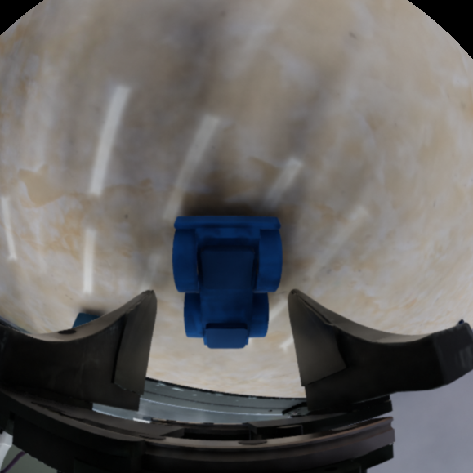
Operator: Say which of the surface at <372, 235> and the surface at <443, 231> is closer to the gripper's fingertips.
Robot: the surface at <372, 235>
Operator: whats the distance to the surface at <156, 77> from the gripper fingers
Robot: 5.0 inches
